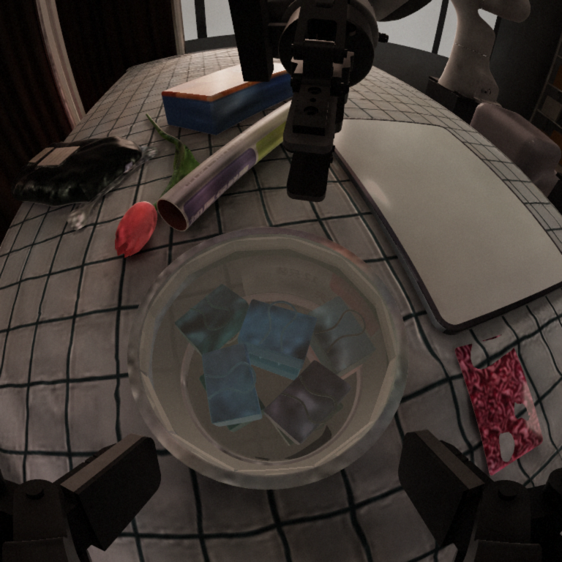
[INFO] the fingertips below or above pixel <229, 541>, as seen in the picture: Above
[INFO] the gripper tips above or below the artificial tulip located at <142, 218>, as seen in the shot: Below
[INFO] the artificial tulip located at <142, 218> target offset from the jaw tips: Left: 9.7 cm / up: 10.7 cm / forward: 9.2 cm
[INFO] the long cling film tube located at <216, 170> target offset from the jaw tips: Left: 4.9 cm / up: 14.9 cm / forward: 11.4 cm
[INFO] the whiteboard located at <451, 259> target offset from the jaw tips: Right: 13.0 cm / up: 8.0 cm / forward: 10.0 cm
